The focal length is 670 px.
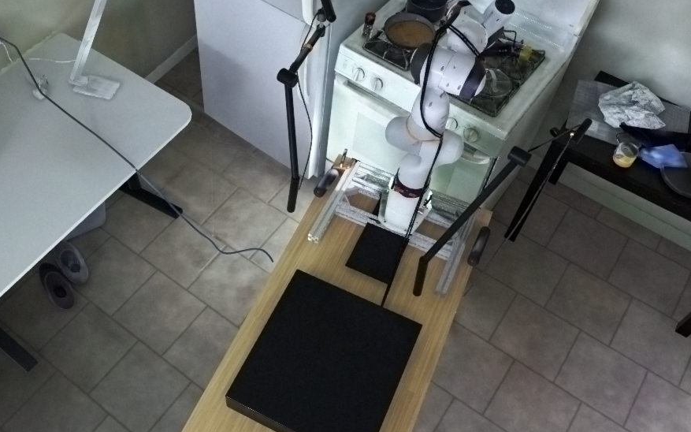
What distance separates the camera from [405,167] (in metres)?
2.291

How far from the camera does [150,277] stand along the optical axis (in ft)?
10.061

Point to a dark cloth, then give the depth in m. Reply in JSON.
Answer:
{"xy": [681, 143], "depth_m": 2.791}

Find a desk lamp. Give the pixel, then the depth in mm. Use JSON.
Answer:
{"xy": [91, 87], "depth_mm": 2695}

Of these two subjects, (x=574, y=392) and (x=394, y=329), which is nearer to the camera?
(x=394, y=329)

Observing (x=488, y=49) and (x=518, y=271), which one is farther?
(x=518, y=271)

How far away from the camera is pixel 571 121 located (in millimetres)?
2821

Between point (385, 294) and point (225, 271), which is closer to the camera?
point (385, 294)

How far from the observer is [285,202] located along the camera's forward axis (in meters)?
3.375

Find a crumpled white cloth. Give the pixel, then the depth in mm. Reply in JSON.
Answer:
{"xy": [616, 110], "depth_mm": 2809}

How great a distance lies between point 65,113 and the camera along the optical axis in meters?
2.560

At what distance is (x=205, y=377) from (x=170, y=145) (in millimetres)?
1302

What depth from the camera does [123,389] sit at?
2768mm

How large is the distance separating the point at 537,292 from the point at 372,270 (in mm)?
1217

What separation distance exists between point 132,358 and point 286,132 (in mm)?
1239

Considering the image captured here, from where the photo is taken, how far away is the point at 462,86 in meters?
1.889

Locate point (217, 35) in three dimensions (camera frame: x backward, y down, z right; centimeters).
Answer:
(-301.5, -82.8, -58.9)

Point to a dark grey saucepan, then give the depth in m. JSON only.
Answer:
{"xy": [434, 8], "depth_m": 2.841}

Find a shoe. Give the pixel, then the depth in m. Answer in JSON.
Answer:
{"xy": [72, 267], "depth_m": 2.996}

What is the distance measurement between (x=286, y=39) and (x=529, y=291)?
1605 millimetres

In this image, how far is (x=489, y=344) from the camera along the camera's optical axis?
10.001 feet

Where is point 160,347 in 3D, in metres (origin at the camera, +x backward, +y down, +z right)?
(-2.885, 0.569, -0.804)
